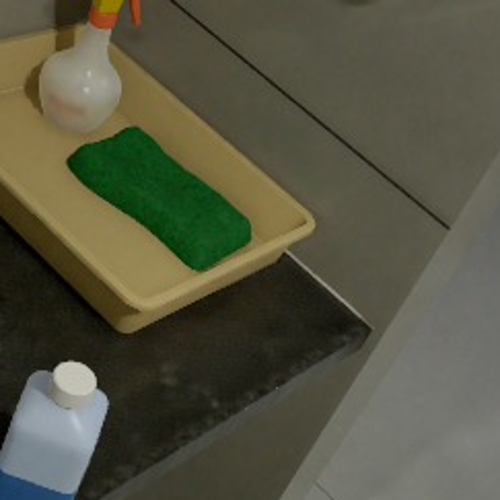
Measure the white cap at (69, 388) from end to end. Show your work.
Physical size ≈ 3.4 cm
Endpoints: (63, 405), (80, 364)
Apparent size = √((80 − 63)² + (405 − 364)²) = 44 px
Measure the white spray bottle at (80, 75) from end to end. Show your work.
Physical size ≈ 10.6 cm
Endpoints: (80, 39), (80, 131)
Apparent size = 131 − 39 = 92 px
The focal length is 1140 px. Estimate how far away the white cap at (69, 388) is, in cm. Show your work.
Depth = focal length × physical size ÷ apparent size = 1140 × 3.4 ÷ 44 = 88.1 cm
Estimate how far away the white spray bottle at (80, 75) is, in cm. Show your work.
Depth = focal length × physical size ÷ apparent size = 1140 × 10.6 ÷ 92 = 131.3 cm
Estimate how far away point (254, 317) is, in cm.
123.0
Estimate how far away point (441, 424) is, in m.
2.403
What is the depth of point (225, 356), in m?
1.170
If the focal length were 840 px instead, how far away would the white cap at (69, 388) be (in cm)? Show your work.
Depth = focal length × physical size ÷ apparent size = 840 × 3.4 ÷ 44 = 64.9 cm
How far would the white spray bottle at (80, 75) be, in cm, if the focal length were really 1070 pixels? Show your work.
Depth = focal length × physical size ÷ apparent size = 1070 × 10.6 ÷ 92 = 123.3 cm
